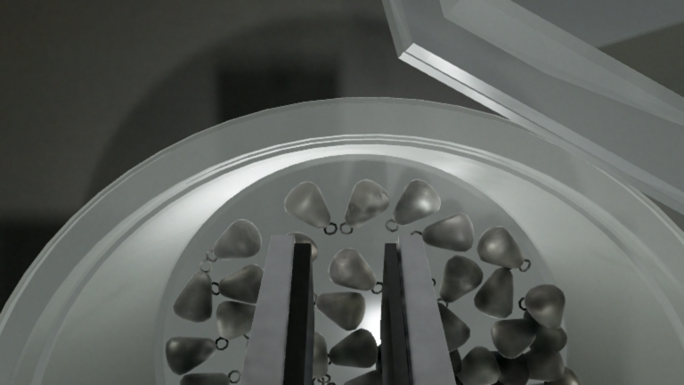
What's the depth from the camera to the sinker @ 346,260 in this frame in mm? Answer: ~144 mm
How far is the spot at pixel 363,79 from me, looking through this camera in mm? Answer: ~149 mm
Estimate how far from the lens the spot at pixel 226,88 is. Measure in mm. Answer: ~149 mm
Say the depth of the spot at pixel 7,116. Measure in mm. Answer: ~150 mm
